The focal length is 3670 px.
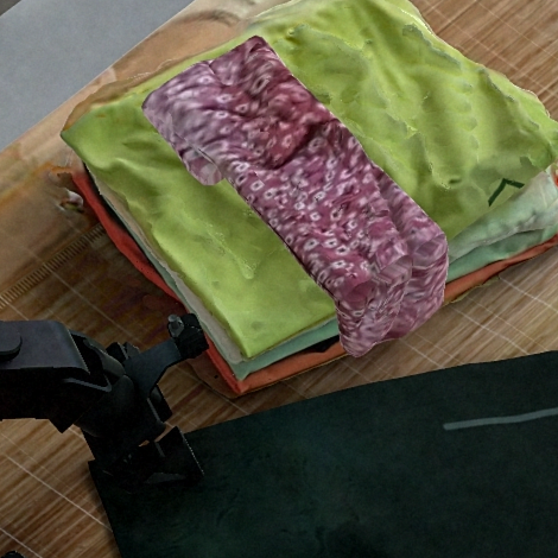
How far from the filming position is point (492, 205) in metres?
3.223

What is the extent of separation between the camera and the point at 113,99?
3.284m

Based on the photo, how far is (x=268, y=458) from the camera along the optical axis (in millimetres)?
3127

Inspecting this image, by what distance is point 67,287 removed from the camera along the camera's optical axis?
3253 mm

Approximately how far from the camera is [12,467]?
312.1 centimetres

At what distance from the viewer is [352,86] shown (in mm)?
3298

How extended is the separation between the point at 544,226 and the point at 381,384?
219 mm

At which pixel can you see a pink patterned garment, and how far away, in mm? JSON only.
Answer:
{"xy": [300, 185], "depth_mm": 3170}

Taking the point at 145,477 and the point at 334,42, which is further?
the point at 334,42

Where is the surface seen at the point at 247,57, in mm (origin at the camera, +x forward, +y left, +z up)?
(3251, 28, 196)

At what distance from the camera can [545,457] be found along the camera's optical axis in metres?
3.136

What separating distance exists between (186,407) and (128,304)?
12.9 centimetres

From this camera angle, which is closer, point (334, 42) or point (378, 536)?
point (378, 536)

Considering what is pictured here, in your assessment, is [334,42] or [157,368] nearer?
[157,368]

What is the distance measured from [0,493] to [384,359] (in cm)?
36.7

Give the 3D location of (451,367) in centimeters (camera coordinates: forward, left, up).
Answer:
(320.4, -15.0, -7.7)

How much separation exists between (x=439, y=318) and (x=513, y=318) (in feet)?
0.214

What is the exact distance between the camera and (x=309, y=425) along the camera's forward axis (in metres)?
3.152
